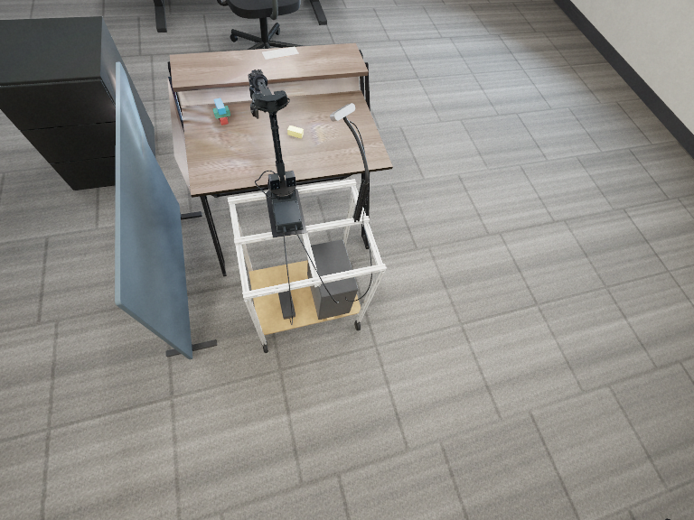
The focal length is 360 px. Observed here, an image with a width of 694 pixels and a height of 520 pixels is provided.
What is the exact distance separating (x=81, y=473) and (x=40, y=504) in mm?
161

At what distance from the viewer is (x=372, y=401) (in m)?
1.744

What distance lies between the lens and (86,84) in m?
1.569

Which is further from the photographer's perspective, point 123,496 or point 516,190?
point 516,190

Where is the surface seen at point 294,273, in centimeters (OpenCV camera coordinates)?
(-26.8, 7.1, 181.7)

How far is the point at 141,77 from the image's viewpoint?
2571mm

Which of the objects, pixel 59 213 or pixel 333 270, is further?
pixel 59 213

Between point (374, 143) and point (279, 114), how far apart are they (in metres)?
0.432

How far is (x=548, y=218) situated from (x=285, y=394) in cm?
200.3

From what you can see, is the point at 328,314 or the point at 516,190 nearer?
the point at 328,314

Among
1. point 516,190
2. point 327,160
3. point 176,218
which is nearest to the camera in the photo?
point 327,160

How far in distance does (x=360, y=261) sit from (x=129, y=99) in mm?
1333

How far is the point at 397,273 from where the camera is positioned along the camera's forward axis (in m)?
2.079

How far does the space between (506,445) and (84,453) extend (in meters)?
1.891

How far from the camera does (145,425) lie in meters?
1.591

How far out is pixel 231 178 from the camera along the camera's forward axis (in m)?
1.373

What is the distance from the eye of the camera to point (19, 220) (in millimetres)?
1967

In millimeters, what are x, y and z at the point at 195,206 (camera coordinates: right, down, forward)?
(-901, -320, 2133)

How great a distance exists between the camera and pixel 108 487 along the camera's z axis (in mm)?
1477

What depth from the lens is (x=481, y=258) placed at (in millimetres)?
2189

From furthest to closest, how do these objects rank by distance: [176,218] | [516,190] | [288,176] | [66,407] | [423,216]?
[516,190]
[423,216]
[176,218]
[66,407]
[288,176]

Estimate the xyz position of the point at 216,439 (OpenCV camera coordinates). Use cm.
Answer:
(-58.2, 80.0, 159.8)

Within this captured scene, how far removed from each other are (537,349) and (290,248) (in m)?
1.481
